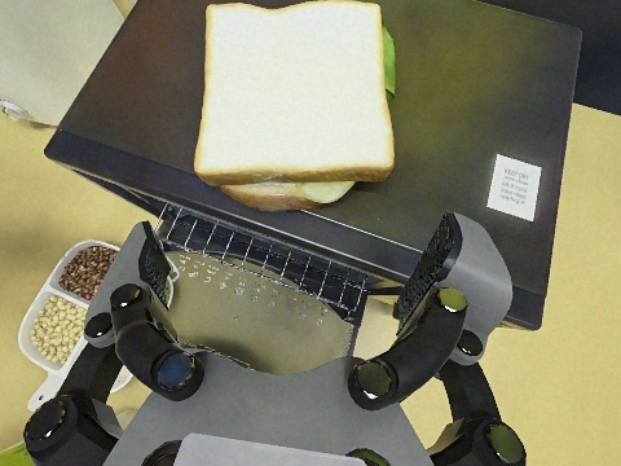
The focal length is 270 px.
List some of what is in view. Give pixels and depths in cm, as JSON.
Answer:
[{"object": "food container", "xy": [30, 351], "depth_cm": 30.6}, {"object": "sandwich", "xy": [315, 114], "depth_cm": 15.0}]

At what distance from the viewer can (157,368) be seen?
0.193ft

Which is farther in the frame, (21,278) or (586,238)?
(586,238)

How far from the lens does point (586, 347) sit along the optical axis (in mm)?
350

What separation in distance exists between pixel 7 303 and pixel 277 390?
0.484 meters

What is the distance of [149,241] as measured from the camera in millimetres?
102

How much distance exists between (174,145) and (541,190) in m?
0.247

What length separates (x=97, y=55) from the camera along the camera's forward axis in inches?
15.28

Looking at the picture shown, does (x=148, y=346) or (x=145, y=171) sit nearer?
(x=148, y=346)

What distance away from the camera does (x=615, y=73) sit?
0.525 m

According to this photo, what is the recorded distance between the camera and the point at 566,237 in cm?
38.5

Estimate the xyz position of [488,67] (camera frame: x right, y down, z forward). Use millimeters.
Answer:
(130, -122, 203)

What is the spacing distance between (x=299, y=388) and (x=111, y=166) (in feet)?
0.627

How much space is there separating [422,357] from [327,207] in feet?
0.391

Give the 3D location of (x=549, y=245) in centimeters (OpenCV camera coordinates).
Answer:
(14.8, 0.8, 17.3)

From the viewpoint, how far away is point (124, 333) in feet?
0.205

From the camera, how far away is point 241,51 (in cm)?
15.8

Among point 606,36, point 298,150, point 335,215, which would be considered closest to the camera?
point 298,150
